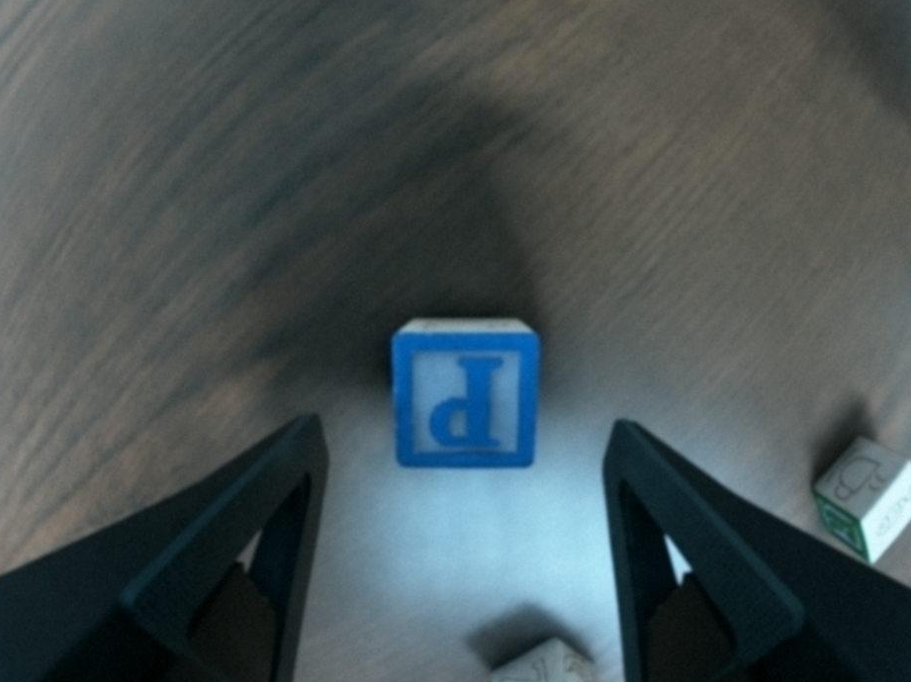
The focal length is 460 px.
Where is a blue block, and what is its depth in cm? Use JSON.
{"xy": [447, 414], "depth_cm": 9.4}
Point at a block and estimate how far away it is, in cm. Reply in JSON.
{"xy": [853, 486], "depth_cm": 10.8}
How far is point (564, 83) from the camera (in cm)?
11.8
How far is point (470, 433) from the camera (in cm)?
9.4
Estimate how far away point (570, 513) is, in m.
0.13
